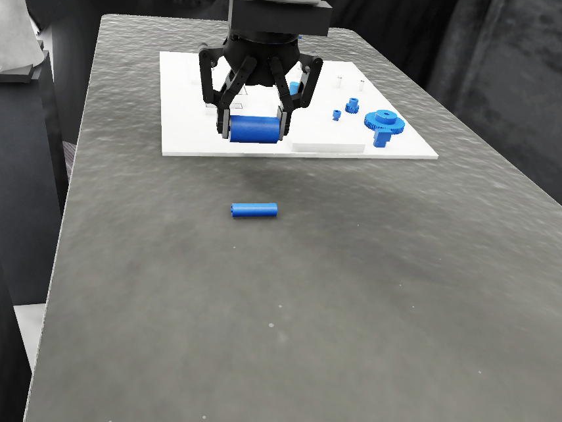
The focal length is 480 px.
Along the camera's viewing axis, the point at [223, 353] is 36.9 centimetres out.
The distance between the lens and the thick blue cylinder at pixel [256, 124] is 56.3 centimetres.
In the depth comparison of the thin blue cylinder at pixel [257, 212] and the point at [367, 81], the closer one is the thin blue cylinder at pixel [257, 212].
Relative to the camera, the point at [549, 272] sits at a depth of 51.4 centimetres.
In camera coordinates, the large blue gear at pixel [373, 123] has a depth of 73.0 centimetres.
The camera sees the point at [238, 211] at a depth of 50.9 centimetres.
